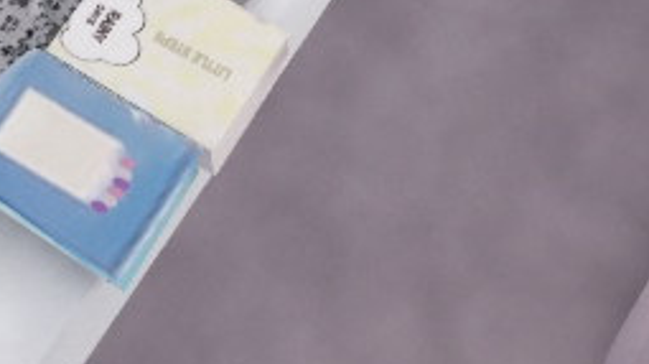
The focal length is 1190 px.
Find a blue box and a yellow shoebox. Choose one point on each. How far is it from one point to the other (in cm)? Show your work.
Blue box: at (100, 207), depth ~ 126.8 cm
Yellow shoebox: at (184, 47), depth ~ 134.6 cm
Offset in the image plane ~ 19.0 cm
Depth offset = 134.6 - 126.8 = 7.8 cm
Distance = sqrt(offset in the image plane**2 + depth offset**2) = sqrt(19.0**2 + 7.8**2) = 20.5 cm
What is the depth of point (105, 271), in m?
1.24
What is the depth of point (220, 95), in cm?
132.0
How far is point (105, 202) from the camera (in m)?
1.27
